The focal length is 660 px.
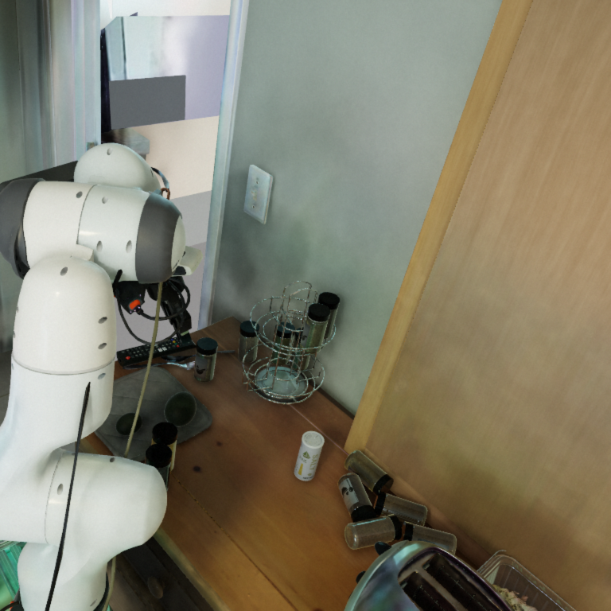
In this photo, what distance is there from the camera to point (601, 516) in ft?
3.168

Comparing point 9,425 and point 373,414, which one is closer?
point 9,425

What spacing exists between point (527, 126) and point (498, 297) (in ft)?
0.829

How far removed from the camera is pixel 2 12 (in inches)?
78.74

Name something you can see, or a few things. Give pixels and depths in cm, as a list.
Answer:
- spice jar [352,488]: 119.2 cm
- wire rack [266,381]: 144.1 cm

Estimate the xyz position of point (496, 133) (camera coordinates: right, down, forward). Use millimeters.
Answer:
(275, -249, 959)

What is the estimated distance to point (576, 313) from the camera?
92.9cm

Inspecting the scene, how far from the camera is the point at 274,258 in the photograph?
149.3 cm

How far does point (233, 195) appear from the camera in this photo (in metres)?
1.522

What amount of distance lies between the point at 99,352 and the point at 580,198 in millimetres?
648

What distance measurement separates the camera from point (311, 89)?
126.8cm

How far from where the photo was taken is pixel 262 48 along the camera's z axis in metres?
1.319

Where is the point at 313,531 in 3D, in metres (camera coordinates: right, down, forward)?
(0.014, 0.391, 1.150)

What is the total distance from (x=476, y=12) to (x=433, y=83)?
0.125 meters

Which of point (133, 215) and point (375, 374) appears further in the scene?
point (375, 374)

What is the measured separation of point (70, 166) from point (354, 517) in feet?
2.592

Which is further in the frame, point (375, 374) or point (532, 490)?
point (375, 374)

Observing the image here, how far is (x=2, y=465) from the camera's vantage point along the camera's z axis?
0.740 meters
